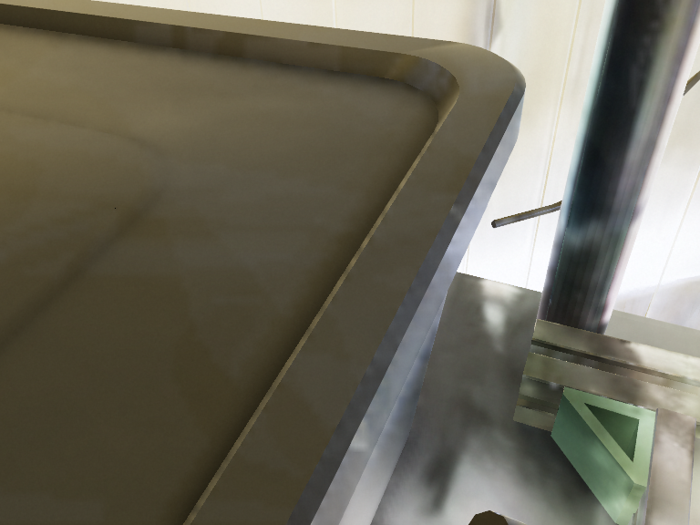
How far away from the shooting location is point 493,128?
0.20 meters

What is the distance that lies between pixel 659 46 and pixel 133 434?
217mm

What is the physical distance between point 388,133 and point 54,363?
125 millimetres

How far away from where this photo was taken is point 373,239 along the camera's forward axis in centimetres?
16.5

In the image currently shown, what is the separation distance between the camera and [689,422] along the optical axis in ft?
0.93

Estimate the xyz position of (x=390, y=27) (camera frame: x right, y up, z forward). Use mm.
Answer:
(43, 252, 711)

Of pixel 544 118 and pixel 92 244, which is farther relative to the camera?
pixel 544 118

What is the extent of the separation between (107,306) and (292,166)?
74mm

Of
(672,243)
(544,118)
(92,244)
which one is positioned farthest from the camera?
(672,243)

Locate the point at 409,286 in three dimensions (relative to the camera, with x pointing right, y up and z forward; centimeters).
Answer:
(1.4, -0.6, 15.2)

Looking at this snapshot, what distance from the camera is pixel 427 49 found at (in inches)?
9.65

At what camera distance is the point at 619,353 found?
1.033ft

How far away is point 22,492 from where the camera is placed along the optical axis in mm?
124

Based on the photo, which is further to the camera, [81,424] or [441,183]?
[441,183]

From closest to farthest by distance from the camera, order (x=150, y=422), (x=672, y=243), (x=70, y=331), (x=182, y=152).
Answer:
(x=150, y=422)
(x=70, y=331)
(x=182, y=152)
(x=672, y=243)

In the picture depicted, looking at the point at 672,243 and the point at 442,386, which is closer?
the point at 442,386

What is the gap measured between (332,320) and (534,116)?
67.2 cm

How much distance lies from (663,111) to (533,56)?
48.9 centimetres

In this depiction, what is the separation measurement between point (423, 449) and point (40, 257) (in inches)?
8.32

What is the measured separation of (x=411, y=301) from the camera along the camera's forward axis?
5.93 inches

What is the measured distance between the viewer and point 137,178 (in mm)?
199

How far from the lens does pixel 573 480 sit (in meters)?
0.31

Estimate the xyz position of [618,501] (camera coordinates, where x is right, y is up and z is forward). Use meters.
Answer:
(0.112, -0.100, 0.282)
